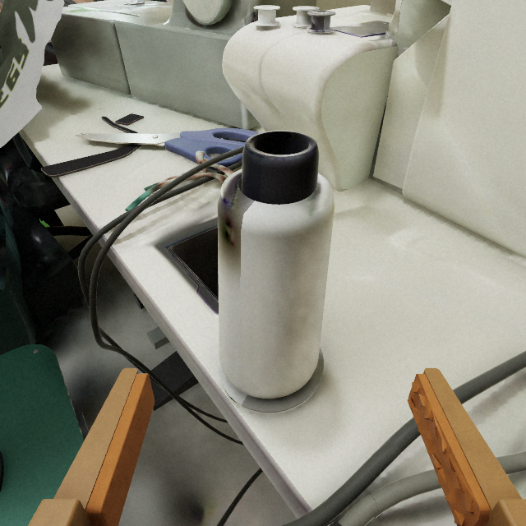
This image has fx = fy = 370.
Query: How far forward, along the gripper's axis, is the cord seen at (401, 442) from the tips of the jaws?
Result: Around 1.6 centimetres.
Query: Is the fingertip distance to the blue handled scissors seen at (179, 145) shorter than 70 centimetres? True or false?
Result: True.
Query: How far forward along the approach axis does the white spools seen at (270, 11) sit relative to the gripper's fingertips?
Result: Around 27.4 centimetres.
